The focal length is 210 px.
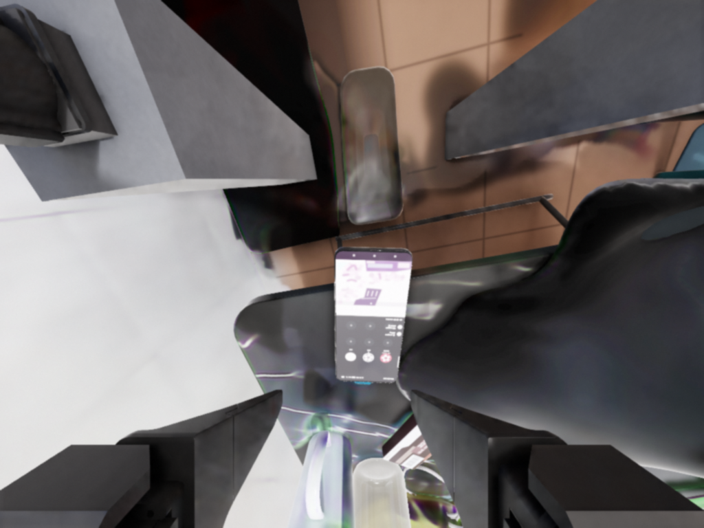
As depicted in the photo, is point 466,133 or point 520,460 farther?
point 466,133

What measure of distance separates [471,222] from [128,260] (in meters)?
1.03

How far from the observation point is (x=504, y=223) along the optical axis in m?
0.82

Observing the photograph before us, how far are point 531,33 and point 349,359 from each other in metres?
1.02

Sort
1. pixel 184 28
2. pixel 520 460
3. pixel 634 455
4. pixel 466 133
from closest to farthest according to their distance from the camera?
pixel 520 460, pixel 184 28, pixel 634 455, pixel 466 133

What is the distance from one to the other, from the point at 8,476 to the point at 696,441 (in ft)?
2.52

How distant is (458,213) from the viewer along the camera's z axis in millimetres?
793

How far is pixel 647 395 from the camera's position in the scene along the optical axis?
0.642 ft

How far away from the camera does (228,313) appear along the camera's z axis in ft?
2.29

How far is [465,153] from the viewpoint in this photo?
1.953ft

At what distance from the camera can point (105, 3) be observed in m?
0.14

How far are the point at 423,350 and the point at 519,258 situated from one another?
5.30 inches

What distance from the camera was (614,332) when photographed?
0.19 metres

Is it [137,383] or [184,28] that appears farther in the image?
[137,383]

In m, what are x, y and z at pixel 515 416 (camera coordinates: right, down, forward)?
(0.201, 0.188, 0.257)

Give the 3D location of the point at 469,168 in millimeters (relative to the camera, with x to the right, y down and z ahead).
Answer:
(423, -342, 750)

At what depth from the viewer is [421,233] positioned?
84.2 centimetres
